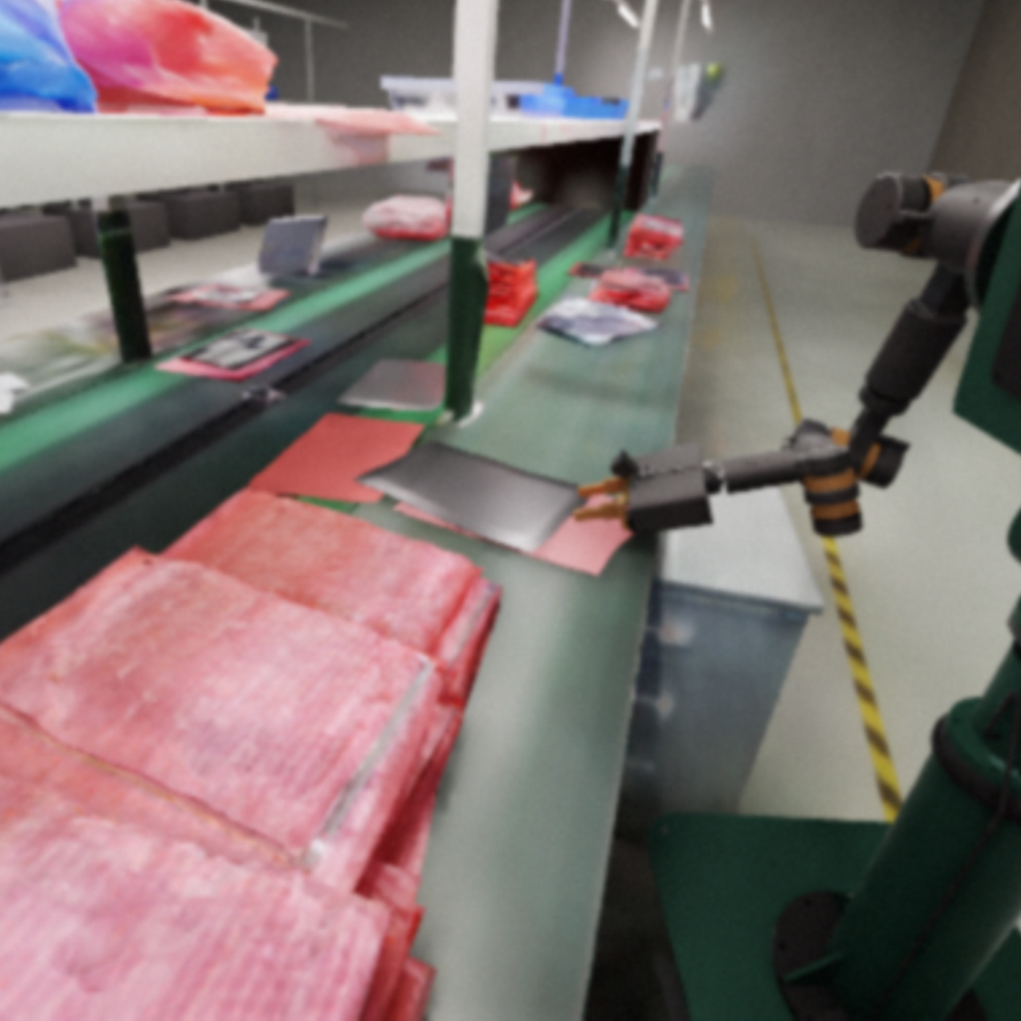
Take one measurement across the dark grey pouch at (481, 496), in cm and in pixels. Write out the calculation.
True size ≈ 28.1 cm
Edge pixels: (381, 465), (564, 522)
Apparent size = √((564 - 381)² + (522 - 465)²) = 192 px
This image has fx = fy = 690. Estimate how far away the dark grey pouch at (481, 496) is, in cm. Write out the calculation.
Depth = focal length · true size / apparent size = 690 · 28.1 / 192 = 101.0 cm
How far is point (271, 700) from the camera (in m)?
0.473
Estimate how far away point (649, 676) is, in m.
1.143
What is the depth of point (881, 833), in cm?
109.9
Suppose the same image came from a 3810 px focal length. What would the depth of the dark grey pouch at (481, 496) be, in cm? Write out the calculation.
Depth = focal length · true size / apparent size = 3810 · 28.1 / 192 = 557.6 cm
